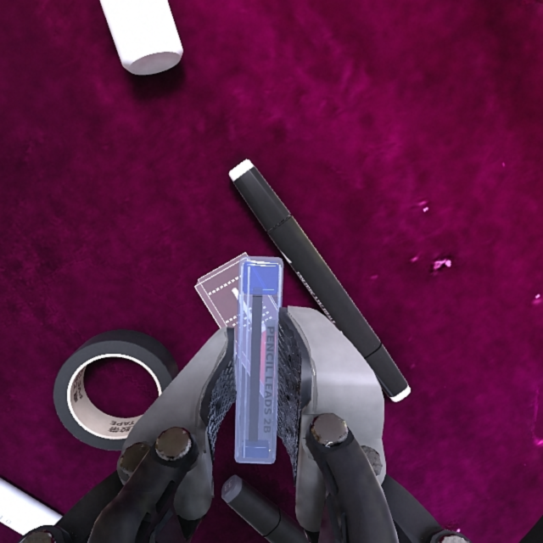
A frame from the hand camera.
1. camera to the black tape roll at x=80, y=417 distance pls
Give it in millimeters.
It's about 197 millimeters away.
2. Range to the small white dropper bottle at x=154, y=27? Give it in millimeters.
I'd say 160 millimeters.
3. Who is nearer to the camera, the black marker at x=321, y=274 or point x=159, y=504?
Point x=159, y=504, I think.
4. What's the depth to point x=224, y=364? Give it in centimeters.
It's 11.7 centimeters away.
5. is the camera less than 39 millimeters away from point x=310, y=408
no
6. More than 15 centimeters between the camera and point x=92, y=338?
yes
